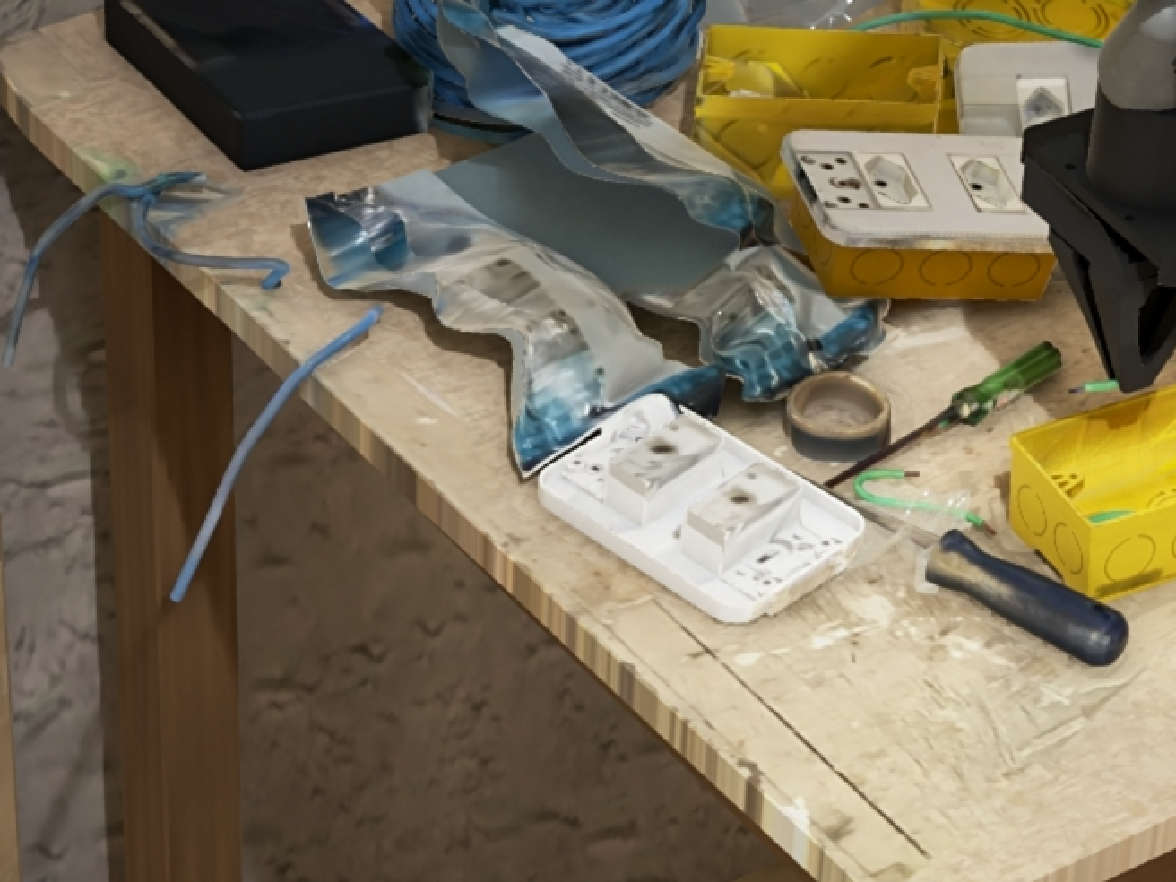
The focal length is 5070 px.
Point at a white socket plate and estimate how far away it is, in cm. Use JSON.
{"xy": [714, 545], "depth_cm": 203.9}
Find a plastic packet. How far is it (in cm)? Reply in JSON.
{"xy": [488, 51], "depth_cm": 215.4}
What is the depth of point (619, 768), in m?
2.890
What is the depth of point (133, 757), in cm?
255.3
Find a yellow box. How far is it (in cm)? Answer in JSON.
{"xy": [1173, 431], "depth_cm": 210.7}
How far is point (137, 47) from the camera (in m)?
2.292
